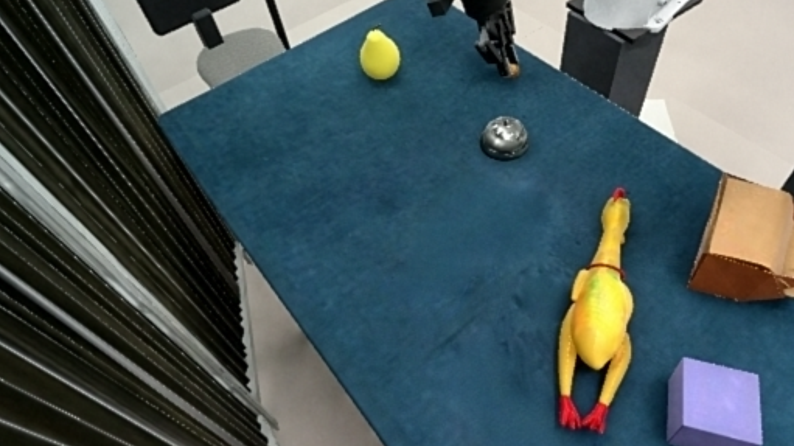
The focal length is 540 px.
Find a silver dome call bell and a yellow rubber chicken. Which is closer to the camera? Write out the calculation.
Silver dome call bell: at (499, 140), depth ≈ 83.2 cm
Yellow rubber chicken: at (609, 313), depth ≈ 61.3 cm
Comparison: 61.3 < 83.2
Answer: yellow rubber chicken
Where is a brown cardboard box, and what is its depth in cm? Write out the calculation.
Pixel: (740, 257)
Edges: (748, 301), (783, 191)
Apparent span = √((783 - 748)² + (301 - 191)²) = 115 px
Real span ≈ 14.2 cm
Depth = focal length × real span / apparent span = 540 × 14.2 / 115 = 66.7 cm
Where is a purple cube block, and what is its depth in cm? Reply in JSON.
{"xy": [707, 412], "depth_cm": 53.2}
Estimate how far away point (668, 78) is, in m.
1.99
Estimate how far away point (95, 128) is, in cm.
86.1
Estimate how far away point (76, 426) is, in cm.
41.5
